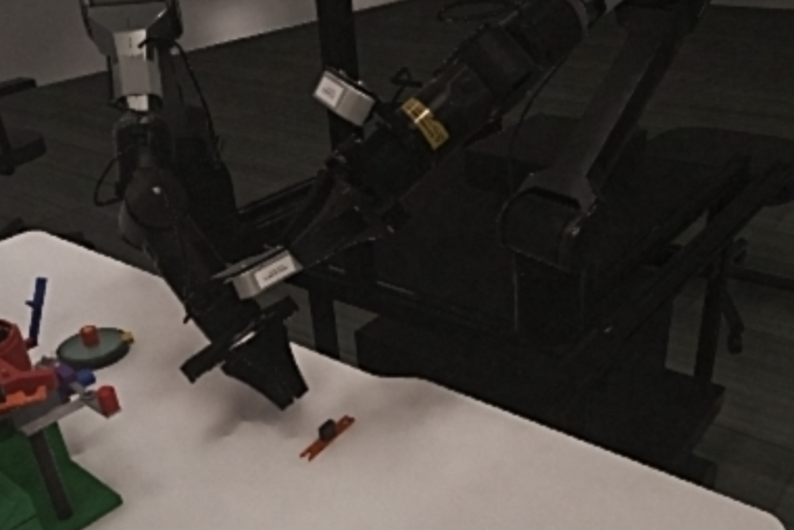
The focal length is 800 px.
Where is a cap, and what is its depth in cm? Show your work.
Position in the image: (78, 357)
Edges: (58, 348), (131, 348)
Size in pixels = 131 - 58 = 73 px
Actual size ~ 8.5 cm
Distance from the camera = focal length * actual size / size in pixels = 800 * 8.5 / 73 = 93.2 cm
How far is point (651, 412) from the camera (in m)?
1.638
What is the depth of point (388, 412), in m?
0.836
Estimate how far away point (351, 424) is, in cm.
81.8
